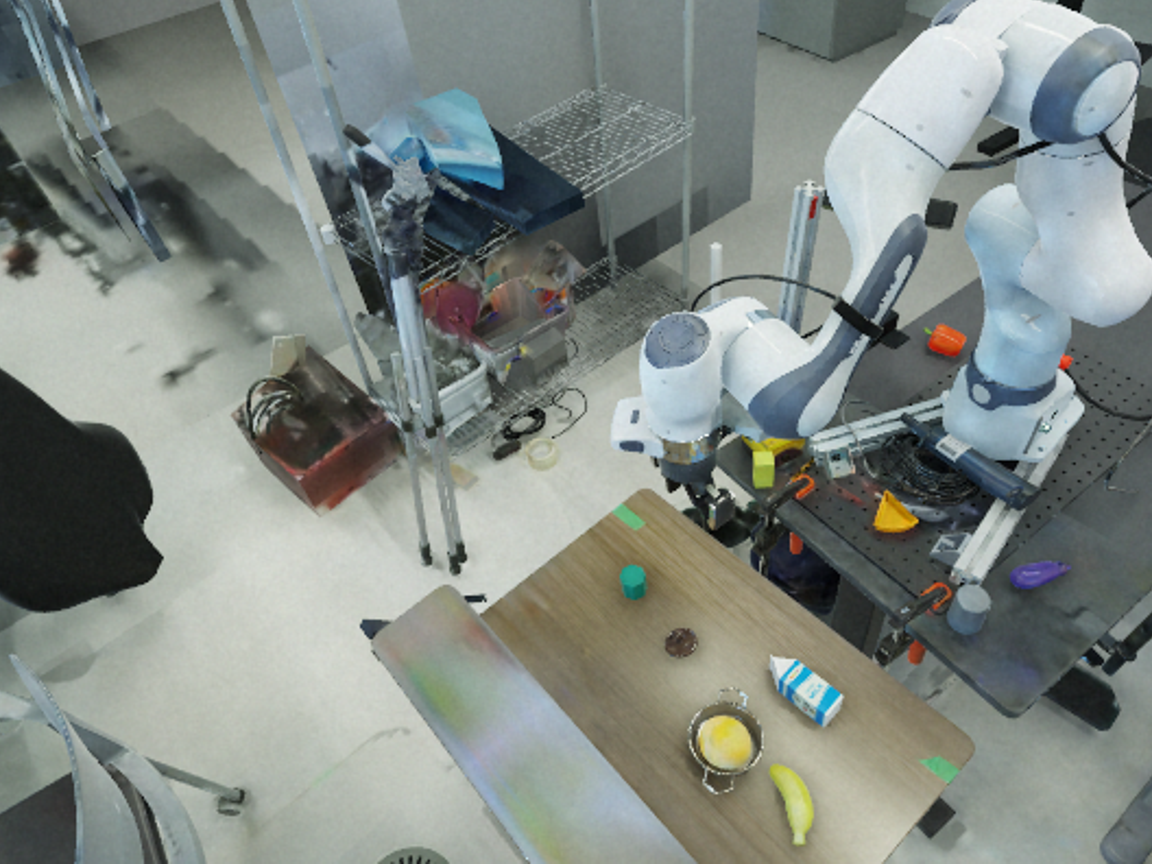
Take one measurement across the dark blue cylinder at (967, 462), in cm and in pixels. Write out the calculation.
True size ≈ 22.4 cm
Edge pixels: (905, 425), (1032, 501)
Size in the image = √((1032 - 905)² + (501 - 425)²) = 148 px
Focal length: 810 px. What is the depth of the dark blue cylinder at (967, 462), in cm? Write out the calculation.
Depth = focal length × true size / size in the image = 810 × 22.4 / 148 = 122.6 cm
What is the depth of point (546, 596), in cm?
128.6
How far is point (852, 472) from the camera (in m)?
1.333
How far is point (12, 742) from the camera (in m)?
1.971
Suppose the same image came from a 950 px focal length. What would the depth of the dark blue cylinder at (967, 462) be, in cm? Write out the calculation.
Depth = focal length × true size / size in the image = 950 × 22.4 / 148 = 143.8 cm
